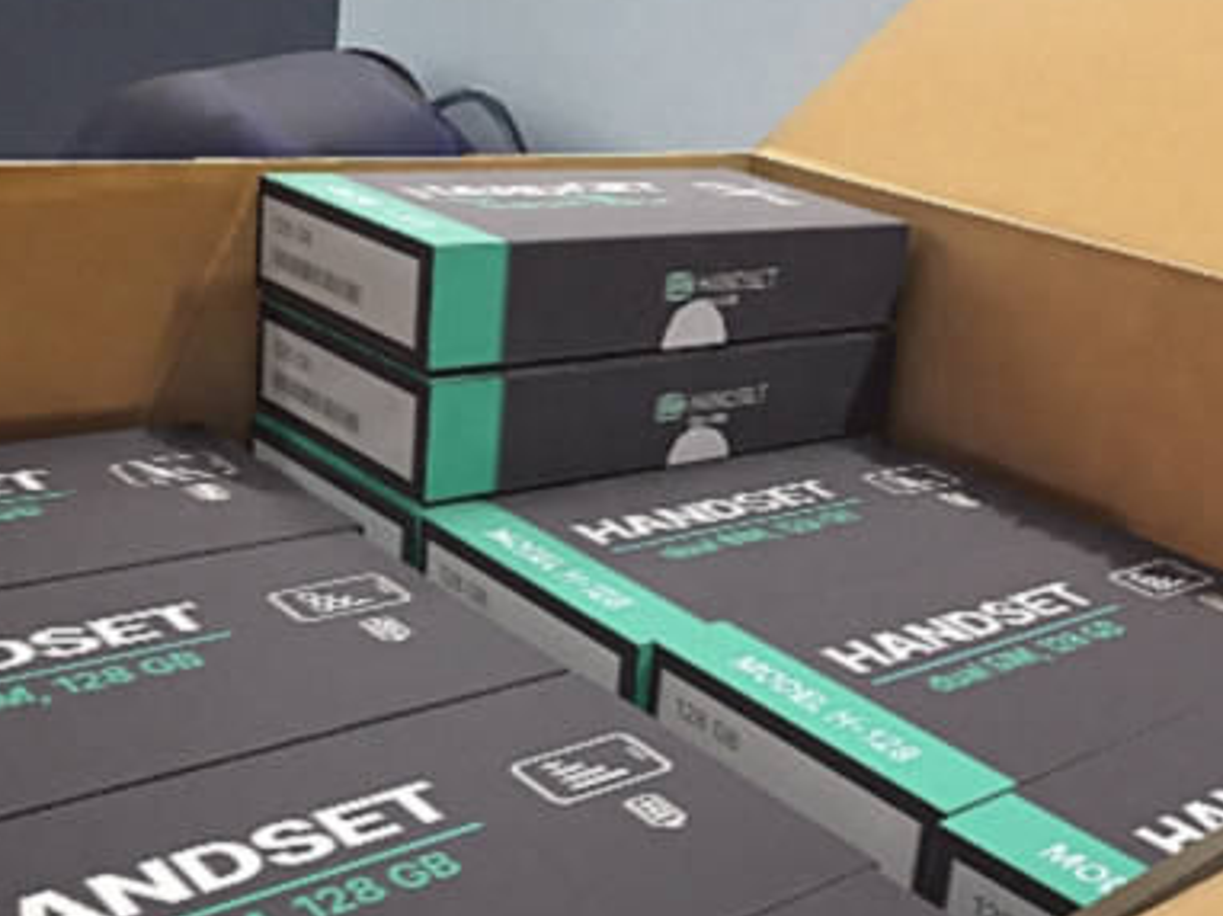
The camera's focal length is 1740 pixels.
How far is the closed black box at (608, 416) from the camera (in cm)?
60.8
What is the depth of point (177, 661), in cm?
40.8
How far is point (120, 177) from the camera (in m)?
0.53
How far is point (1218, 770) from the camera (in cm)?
42.3
